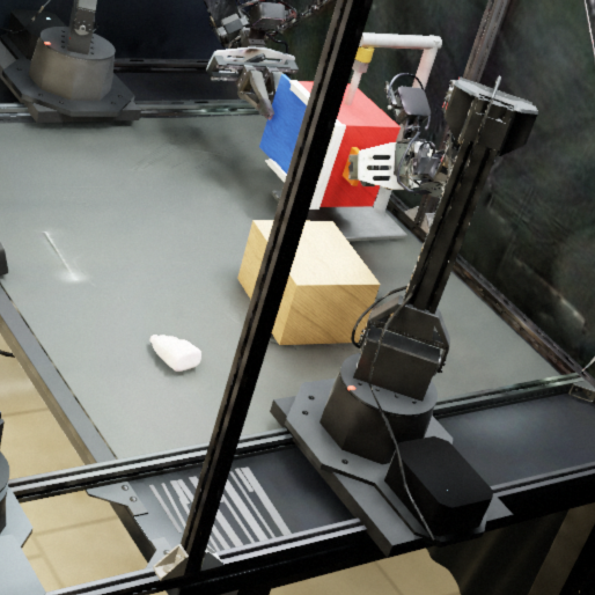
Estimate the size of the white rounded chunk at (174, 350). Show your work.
Physical size ≈ 6.5 cm
Edge pixels: (156, 336), (195, 366)
Size in pixels = √((195 − 156)² + (366 − 336)²) = 49 px
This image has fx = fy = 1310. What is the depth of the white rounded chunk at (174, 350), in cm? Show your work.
Depth = focal length × physical size ÷ size in pixels = 1310 × 6.5 ÷ 49 = 173.8 cm
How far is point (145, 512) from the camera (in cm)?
145.6
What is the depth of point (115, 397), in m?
1.609
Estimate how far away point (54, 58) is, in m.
2.119
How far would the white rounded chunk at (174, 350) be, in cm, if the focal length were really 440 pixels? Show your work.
Depth = focal length × physical size ÷ size in pixels = 440 × 6.5 ÷ 49 = 58.4 cm
